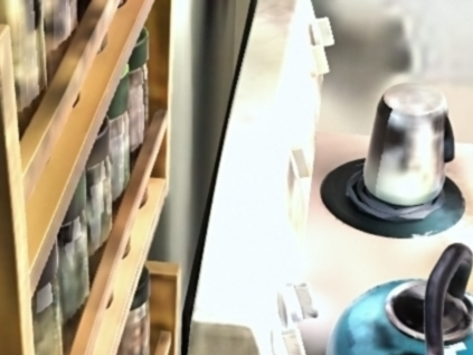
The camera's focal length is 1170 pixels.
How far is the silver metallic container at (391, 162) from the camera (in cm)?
150.6
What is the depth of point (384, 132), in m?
1.479
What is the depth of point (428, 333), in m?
1.069
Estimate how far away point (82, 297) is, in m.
0.503
